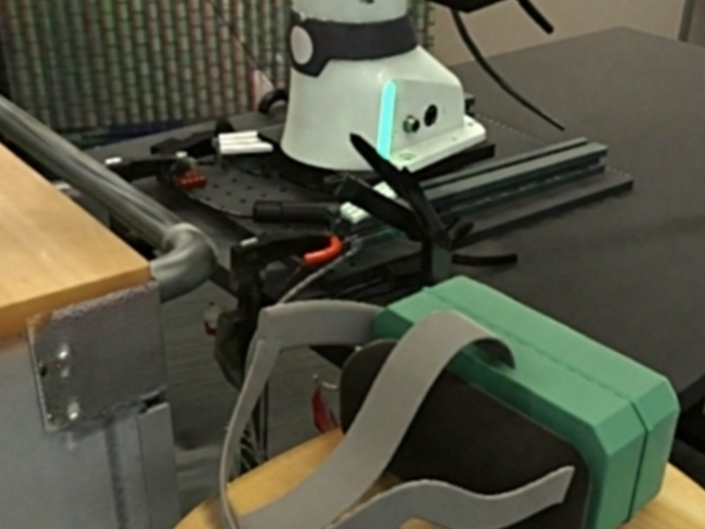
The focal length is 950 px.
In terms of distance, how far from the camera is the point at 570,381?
1.497ft

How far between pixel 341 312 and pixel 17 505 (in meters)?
0.221

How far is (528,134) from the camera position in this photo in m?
1.242

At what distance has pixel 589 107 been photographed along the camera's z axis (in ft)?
4.436

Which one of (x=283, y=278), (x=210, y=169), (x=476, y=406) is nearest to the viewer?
(x=476, y=406)

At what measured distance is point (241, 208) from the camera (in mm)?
977

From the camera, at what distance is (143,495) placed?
0.615m

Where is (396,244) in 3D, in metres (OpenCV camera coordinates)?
(0.042, -0.019, 0.910)

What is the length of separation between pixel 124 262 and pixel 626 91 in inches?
41.76

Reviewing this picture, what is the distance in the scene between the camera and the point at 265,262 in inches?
32.47

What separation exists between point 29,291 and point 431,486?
27.5 centimetres

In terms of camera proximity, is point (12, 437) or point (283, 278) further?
point (283, 278)

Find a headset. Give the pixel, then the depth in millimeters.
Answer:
[580, 445], 435 millimeters

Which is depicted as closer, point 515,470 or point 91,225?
point 515,470

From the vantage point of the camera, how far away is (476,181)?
3.184ft

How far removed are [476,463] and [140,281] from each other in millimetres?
226

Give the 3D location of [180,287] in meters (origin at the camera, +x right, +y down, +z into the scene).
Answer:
(-0.105, 0.015, 0.602)

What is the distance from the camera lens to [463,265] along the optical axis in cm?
90.1
